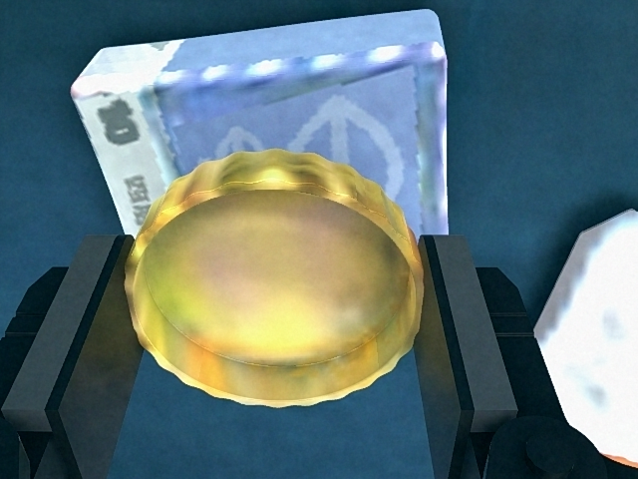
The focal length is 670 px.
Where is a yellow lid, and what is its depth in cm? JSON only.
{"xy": [333, 286], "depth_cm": 11.5}
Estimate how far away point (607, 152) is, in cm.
16.2
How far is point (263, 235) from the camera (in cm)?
10.9
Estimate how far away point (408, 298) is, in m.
0.114
